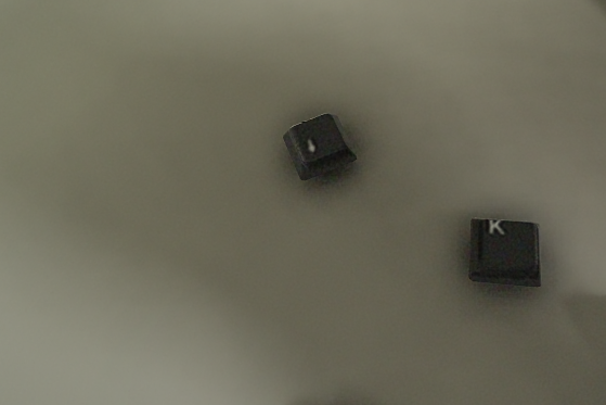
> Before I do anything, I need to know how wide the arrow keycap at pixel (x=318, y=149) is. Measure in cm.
1.8
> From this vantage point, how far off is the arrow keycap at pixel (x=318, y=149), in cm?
15.0
